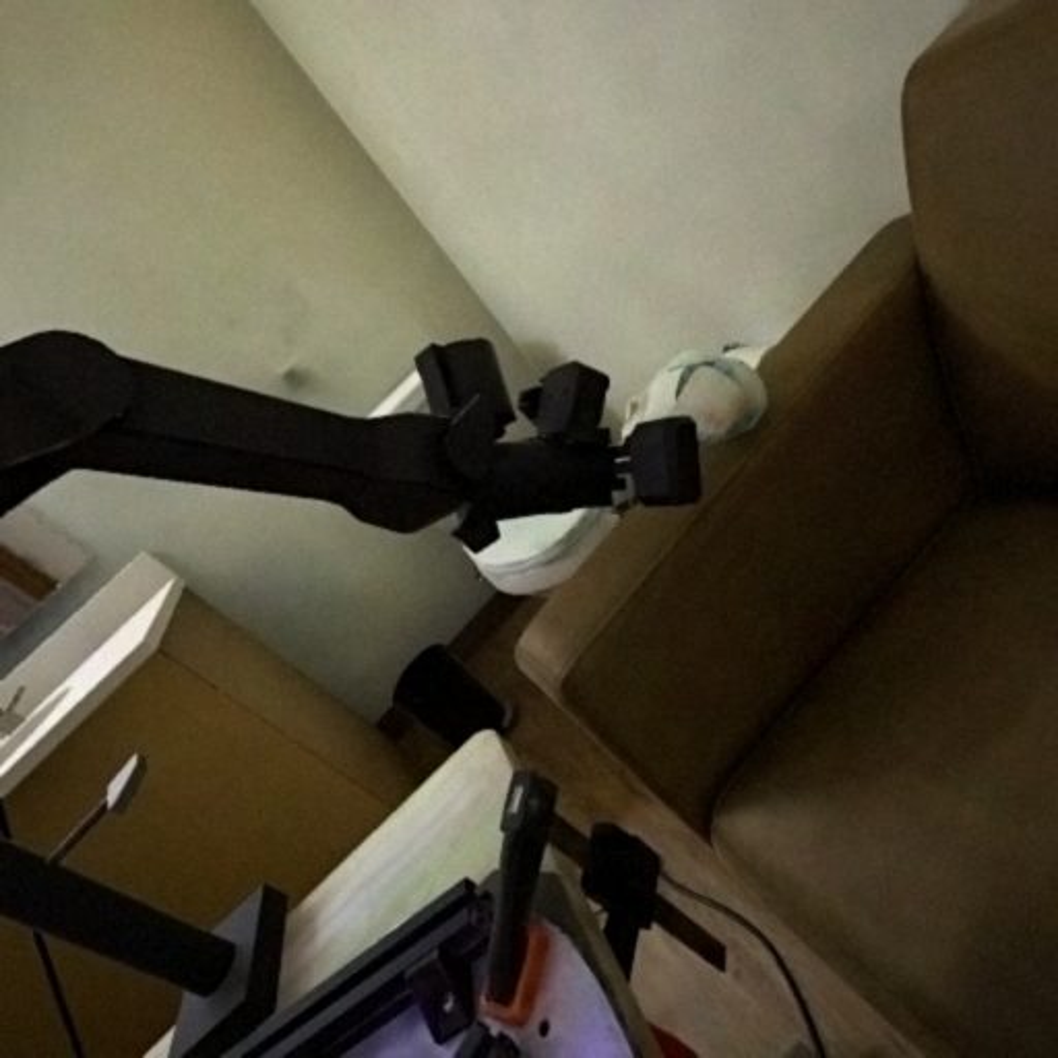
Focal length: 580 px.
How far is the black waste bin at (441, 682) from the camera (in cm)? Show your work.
Actual size: about 18.0 cm
Edges: (431, 731), (475, 676)
Apparent size = sqrt((475 - 431)^2 + (731 - 676)^2) = 70 px
Distance = focal length * actual size / apparent size = 580 * 18.0 / 70 = 149.1 cm
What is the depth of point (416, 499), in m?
0.331
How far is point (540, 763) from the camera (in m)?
1.445
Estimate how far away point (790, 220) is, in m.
0.868
